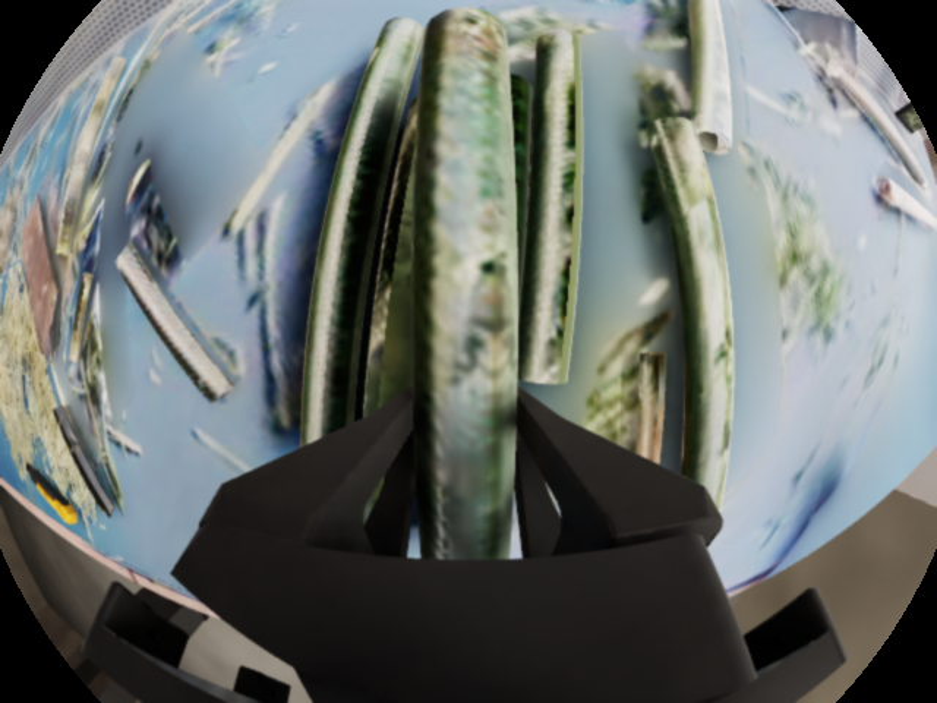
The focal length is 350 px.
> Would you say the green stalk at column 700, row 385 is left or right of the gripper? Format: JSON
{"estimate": "right"}
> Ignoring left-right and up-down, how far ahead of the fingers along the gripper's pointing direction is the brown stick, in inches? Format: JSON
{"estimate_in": 0.9}
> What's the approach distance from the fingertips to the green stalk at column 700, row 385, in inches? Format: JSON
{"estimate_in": 1.1}
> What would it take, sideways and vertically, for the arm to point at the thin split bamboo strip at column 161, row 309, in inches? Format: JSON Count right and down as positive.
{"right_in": -7.5, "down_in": -0.7}
